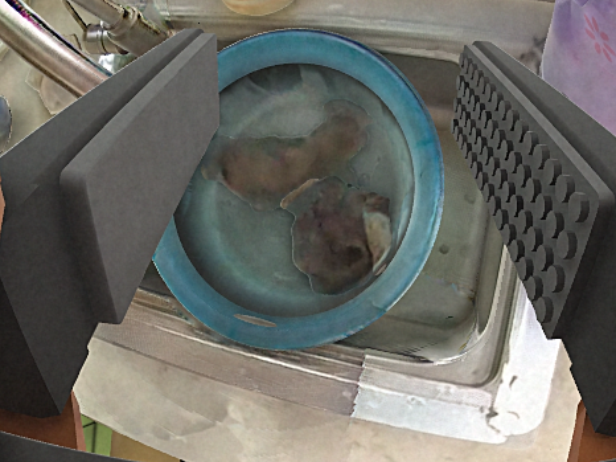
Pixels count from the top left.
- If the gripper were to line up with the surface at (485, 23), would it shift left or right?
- Right.
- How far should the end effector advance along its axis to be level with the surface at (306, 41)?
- Approximately 0.417 meters.
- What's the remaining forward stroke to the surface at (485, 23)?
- Approximately 0.386 meters.
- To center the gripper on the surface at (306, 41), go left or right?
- Left.
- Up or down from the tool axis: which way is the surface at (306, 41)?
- Down.
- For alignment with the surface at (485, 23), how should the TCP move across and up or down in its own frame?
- Right by 0.146 meters; down by 0.059 meters.
